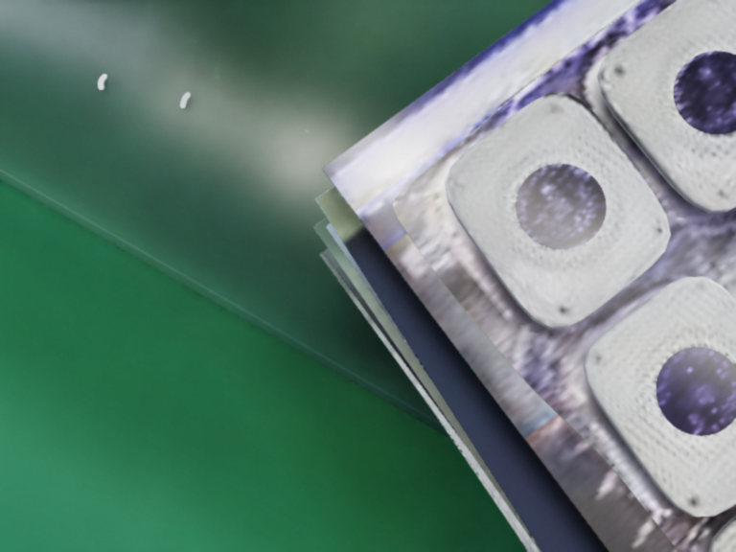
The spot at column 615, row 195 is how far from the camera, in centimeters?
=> 13.8
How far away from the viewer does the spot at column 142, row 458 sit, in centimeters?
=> 28.7
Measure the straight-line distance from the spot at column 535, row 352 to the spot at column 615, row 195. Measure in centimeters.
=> 3.8
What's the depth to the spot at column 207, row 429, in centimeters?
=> 28.8
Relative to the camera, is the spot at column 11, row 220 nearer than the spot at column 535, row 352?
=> No
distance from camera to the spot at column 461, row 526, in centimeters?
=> 28.4
